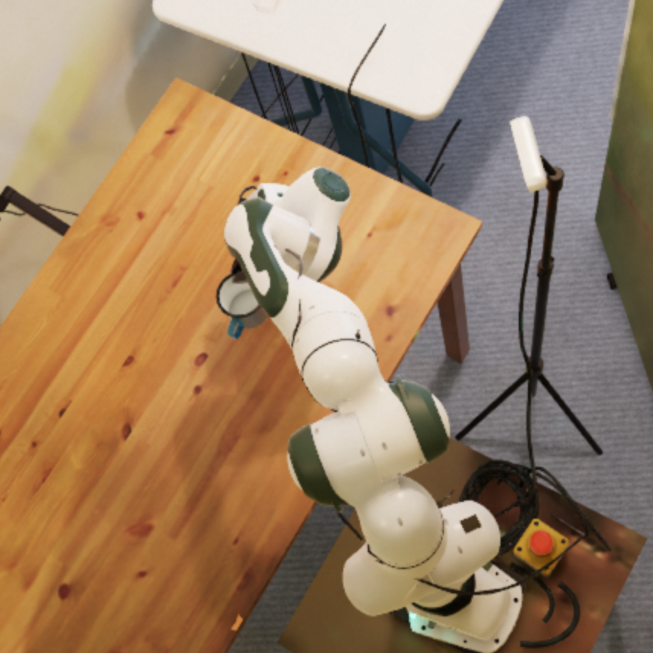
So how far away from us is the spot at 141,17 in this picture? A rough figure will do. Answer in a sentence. The distance between the lens and the spot at 141,17 is 2.5 m.
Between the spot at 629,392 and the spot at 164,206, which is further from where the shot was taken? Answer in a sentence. Of the spot at 164,206 and the spot at 629,392, the more distant from the viewpoint is the spot at 629,392.
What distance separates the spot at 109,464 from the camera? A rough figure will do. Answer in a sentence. From the viewpoint of this photo, the spot at 109,464 is 2.0 m away.
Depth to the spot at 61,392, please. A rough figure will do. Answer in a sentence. The spot at 61,392 sits 2.0 m from the camera.
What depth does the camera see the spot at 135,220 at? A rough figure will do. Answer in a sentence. The spot at 135,220 lies at roughly 2.1 m from the camera.
